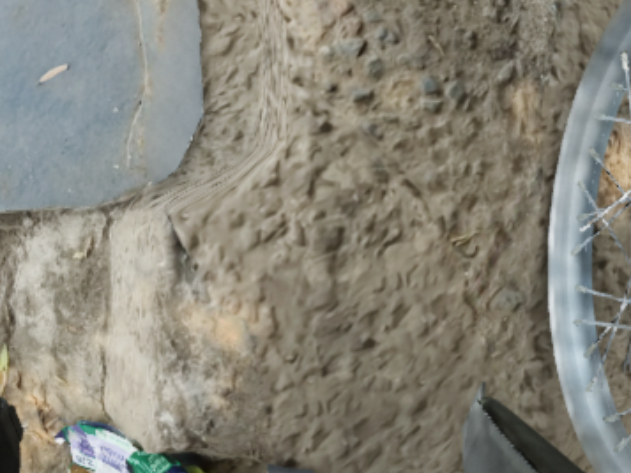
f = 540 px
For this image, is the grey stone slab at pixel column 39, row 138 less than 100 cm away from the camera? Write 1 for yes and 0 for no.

1

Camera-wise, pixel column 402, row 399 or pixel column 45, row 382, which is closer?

Pixel column 402, row 399

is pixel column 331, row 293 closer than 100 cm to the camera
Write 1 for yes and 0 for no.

1

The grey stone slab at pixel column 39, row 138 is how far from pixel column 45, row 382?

Roughly 34.1 cm

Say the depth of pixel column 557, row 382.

Roughly 60.0 cm

